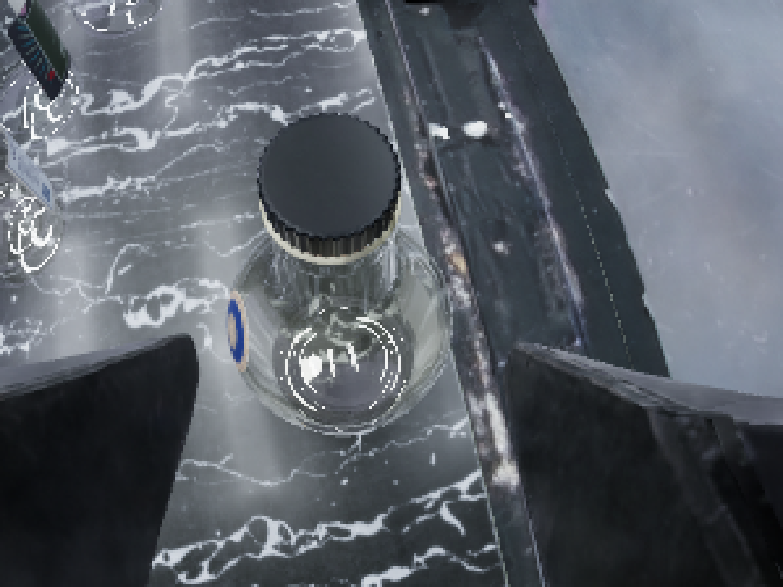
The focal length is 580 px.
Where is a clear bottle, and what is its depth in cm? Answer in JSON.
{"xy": [323, 347], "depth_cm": 17.3}
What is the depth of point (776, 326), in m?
0.364
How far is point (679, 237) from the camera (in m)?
0.387
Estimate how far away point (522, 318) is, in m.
0.363
